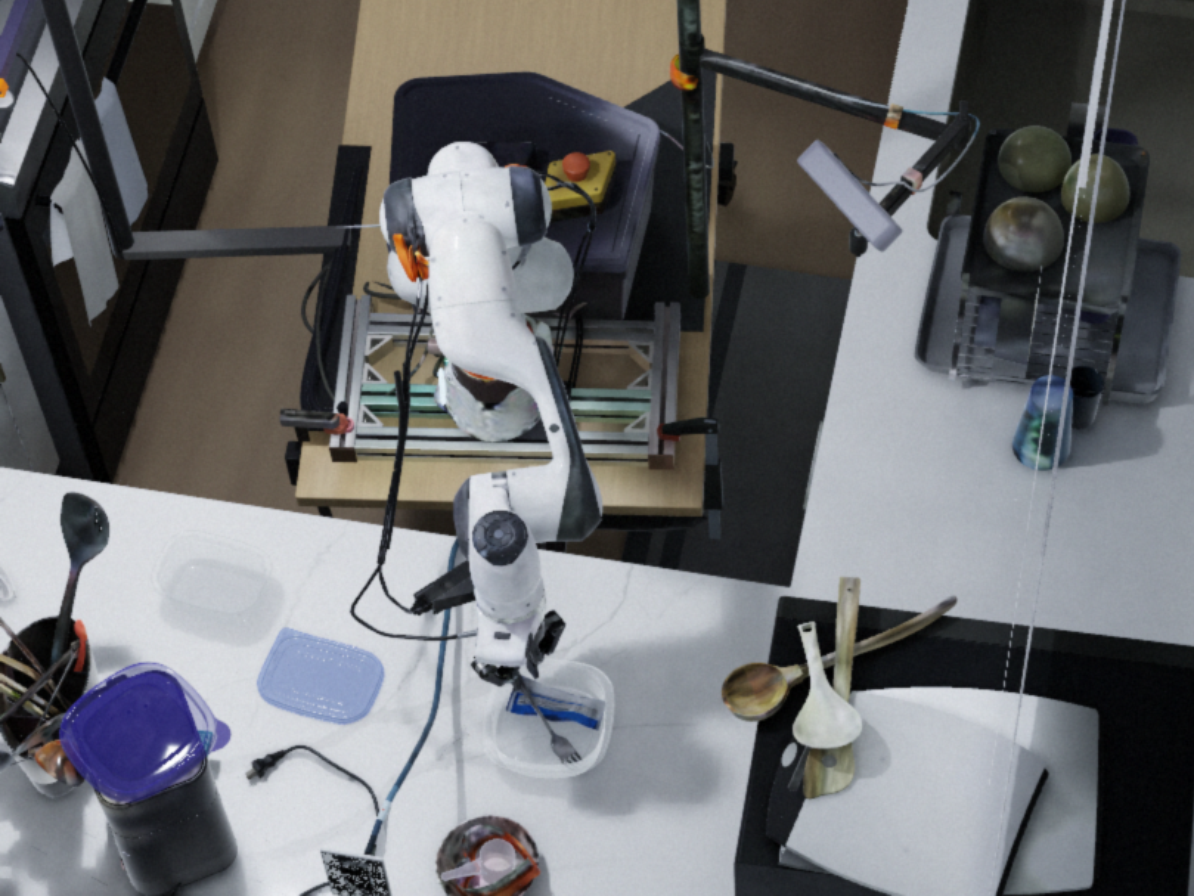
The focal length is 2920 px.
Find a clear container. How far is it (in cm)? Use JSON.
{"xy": [207, 571], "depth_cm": 403.1}
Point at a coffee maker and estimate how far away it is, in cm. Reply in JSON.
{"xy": [158, 861], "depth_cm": 368.4}
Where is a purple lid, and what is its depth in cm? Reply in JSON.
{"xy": [139, 726], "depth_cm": 360.6}
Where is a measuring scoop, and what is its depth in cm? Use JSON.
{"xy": [502, 858], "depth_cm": 378.2}
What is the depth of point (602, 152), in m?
4.358
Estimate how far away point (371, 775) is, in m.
3.856
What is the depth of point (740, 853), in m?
3.428
